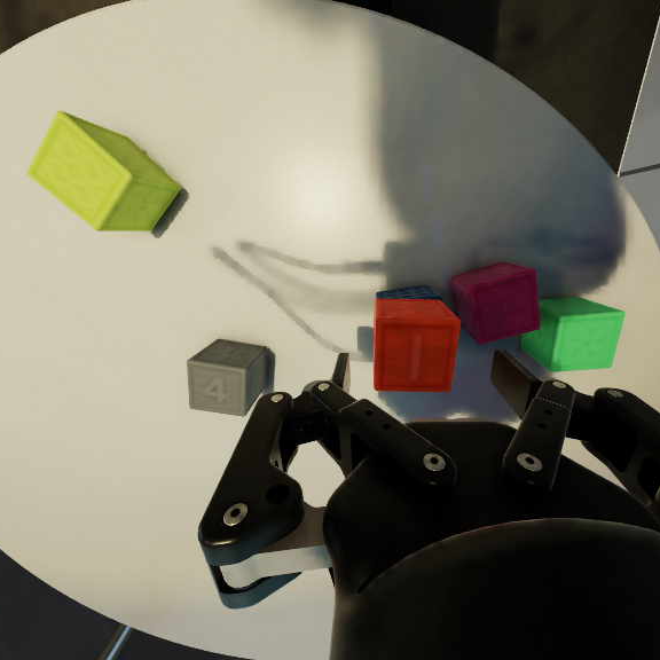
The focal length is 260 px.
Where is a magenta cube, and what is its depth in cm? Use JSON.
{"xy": [503, 307], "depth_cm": 21.8}
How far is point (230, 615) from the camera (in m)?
0.47
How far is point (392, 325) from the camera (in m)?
0.17
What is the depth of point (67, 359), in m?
0.30
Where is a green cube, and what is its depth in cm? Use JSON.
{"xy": [589, 340], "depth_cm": 22.8}
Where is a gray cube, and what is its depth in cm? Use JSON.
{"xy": [226, 379], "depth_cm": 24.2}
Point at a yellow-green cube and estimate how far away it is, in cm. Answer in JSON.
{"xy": [69, 152], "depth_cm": 18.1}
